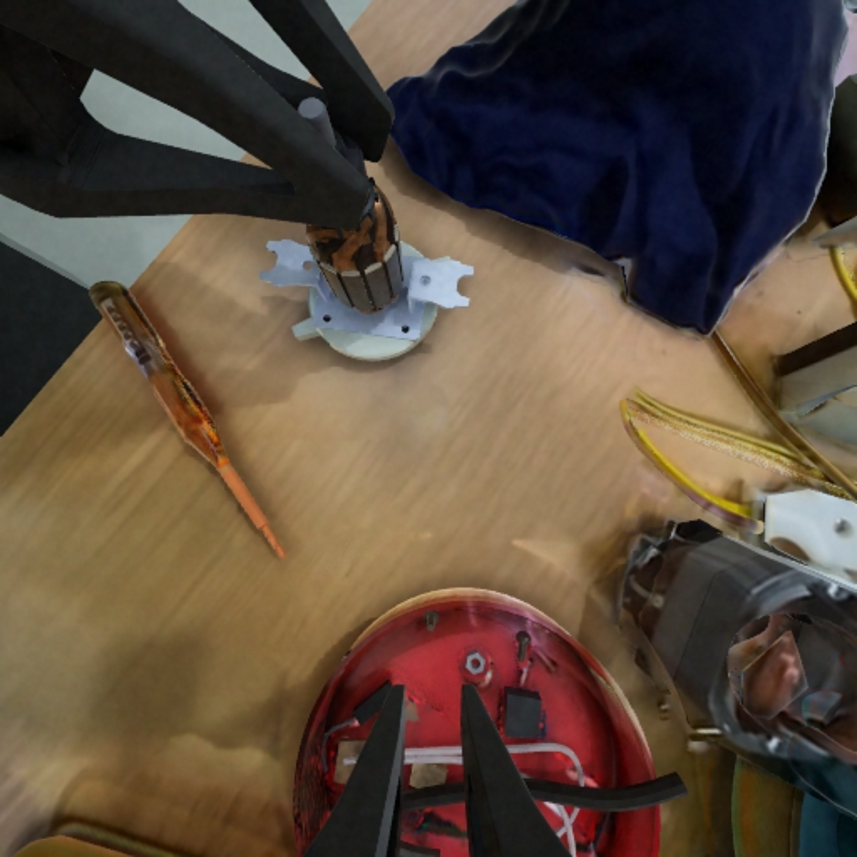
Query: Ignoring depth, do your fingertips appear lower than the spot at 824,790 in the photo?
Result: No.
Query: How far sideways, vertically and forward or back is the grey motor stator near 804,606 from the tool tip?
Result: Right 10.1 centimeters; up 2.0 centimeters; forward 1.0 centimeters.
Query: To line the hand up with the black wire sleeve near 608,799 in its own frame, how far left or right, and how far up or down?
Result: Right 5.3 centimeters; down 4.3 centimeters.
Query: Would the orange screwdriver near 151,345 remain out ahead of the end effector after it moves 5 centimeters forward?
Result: Yes.
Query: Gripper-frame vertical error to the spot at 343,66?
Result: Up 14.6 centimeters.
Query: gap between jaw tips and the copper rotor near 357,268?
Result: Around 12.3 centimeters.
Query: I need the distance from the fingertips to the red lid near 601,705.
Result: Around 7.7 centimeters.
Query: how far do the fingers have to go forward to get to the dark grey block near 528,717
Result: Around 2.4 centimeters.
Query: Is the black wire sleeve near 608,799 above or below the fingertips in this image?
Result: Below.
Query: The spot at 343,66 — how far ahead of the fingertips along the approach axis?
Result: Around 1.1 centimeters.
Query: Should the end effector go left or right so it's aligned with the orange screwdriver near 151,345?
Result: Left.
